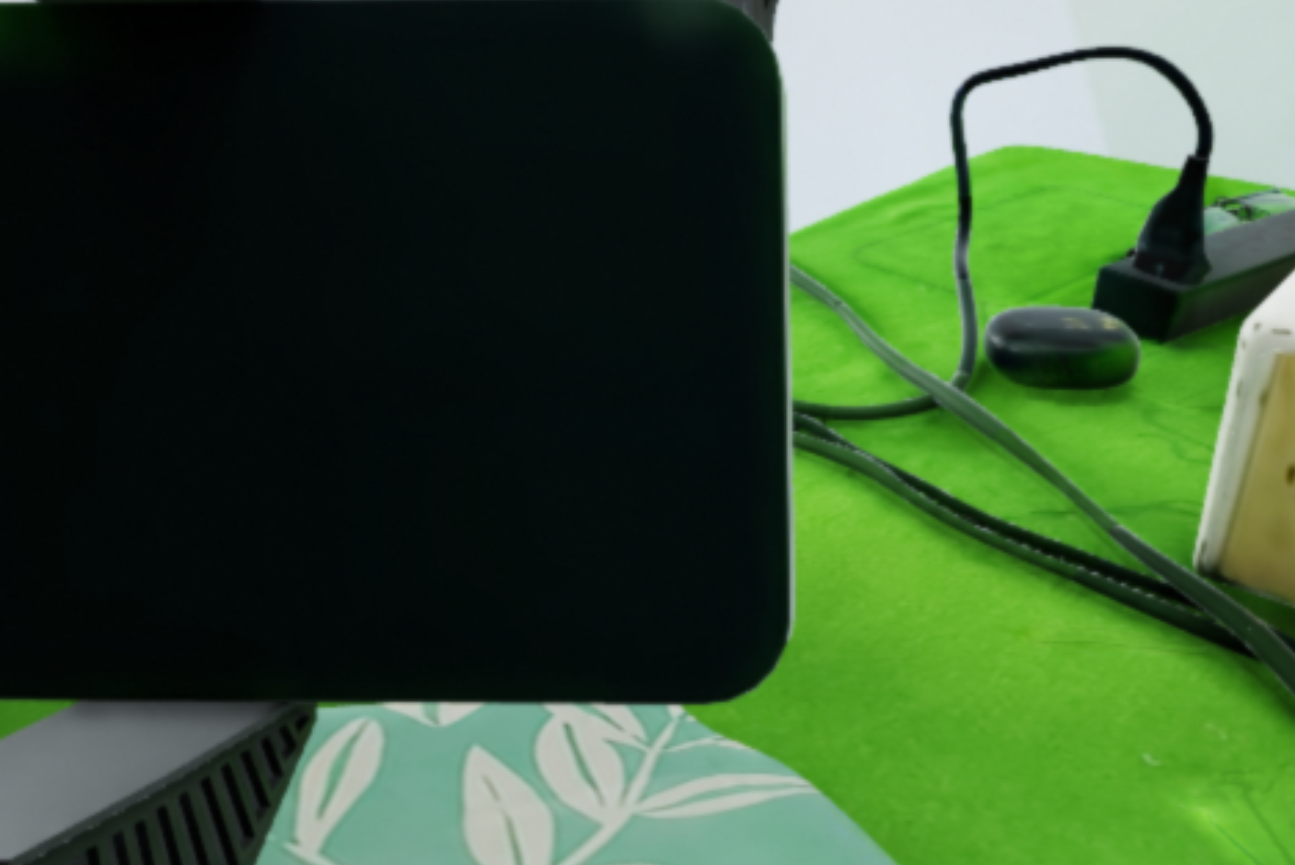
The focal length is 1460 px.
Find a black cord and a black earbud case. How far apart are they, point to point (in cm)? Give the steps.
Black cord: at (796, 421), depth ≈ 48.8 cm
Black earbud case: at (1058, 341), depth ≈ 52.3 cm
Gap across the image ≈ 9.7 cm
Depth gap = 52.3 - 48.8 = 3.5 cm
Total distance = √(gap across the image² + depth gap²) = √(9.7² + 3.5²) = 10.3 cm
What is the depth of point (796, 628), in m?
0.382
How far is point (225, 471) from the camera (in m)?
0.176
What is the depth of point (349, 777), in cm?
31.0
